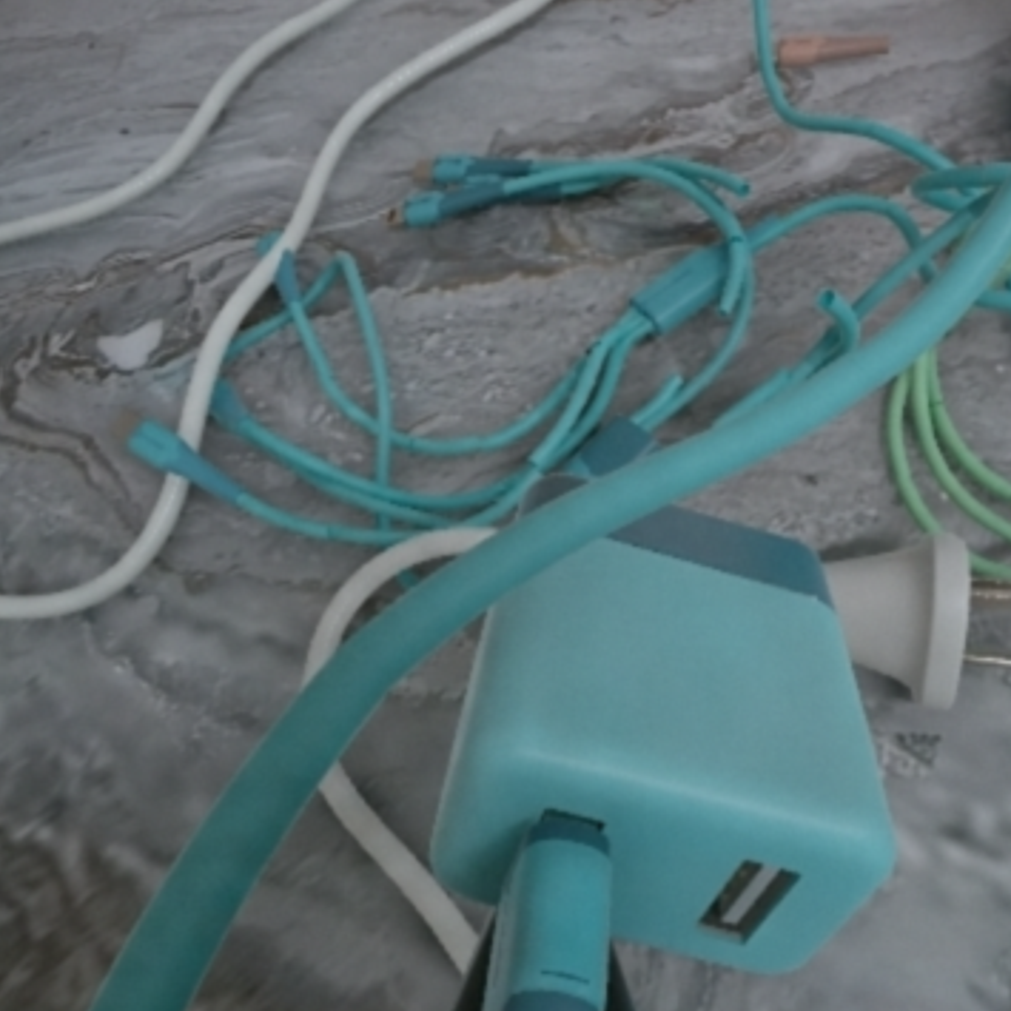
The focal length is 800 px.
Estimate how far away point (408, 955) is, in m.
0.16
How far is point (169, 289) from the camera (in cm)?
25.4
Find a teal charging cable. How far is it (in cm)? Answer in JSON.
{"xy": [209, 872], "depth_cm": 3.4}
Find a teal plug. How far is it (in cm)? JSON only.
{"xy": [662, 773], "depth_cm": 6.7}
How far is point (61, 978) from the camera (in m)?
0.17
